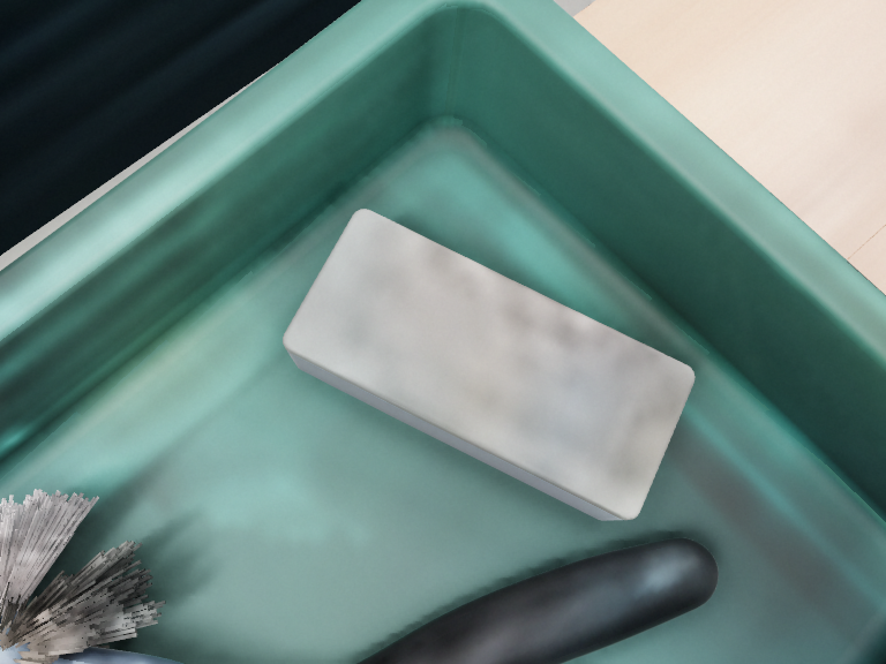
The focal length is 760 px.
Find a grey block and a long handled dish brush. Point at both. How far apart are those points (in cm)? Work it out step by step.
Grey block: pixel (388, 322), depth: about 24.1 cm
Long handled dish brush: pixel (492, 621), depth: about 23.1 cm
Difference across the image: about 9.7 cm
Depth difference = 24.1 - 23.1 = 1.0 cm
Straight-line distance = sqrt(difference across the image^2 + depth difference^2) = sqrt(9.7^2 + 1.0^2) = 9.8 cm
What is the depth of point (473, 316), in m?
0.243
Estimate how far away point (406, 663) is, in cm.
22.7
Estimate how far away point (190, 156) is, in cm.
20.7
